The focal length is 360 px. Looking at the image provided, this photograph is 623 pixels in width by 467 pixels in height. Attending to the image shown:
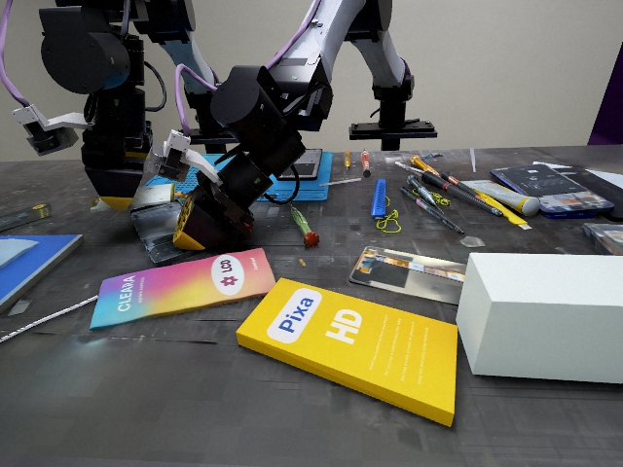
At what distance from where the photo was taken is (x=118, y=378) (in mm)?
297

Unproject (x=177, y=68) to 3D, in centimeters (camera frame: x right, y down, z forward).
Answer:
(-15.3, -18.9, 41.2)

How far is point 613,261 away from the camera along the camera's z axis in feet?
0.904

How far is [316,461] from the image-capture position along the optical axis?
0.234 meters

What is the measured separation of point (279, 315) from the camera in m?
0.328

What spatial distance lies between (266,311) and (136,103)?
0.968 ft

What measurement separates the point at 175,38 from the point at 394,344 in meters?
0.640

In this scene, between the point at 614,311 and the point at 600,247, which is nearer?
the point at 614,311

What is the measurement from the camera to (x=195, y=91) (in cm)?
82.1

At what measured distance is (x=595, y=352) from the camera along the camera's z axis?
25.7cm

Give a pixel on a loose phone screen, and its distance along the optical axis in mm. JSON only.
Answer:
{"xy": [380, 267], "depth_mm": 407}

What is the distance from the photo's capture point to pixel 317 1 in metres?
0.467

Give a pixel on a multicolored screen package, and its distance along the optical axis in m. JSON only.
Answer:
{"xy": [248, 279], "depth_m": 0.391}

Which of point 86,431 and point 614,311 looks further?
point 86,431

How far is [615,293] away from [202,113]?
86.7cm

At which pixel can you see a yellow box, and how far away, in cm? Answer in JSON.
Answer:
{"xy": [365, 341], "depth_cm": 29.7}

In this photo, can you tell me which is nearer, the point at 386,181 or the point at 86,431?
the point at 86,431

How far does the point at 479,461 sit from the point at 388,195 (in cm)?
40.5

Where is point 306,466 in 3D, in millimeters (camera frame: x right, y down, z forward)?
(-3, 150, 232)

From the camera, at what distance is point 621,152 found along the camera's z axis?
690 millimetres
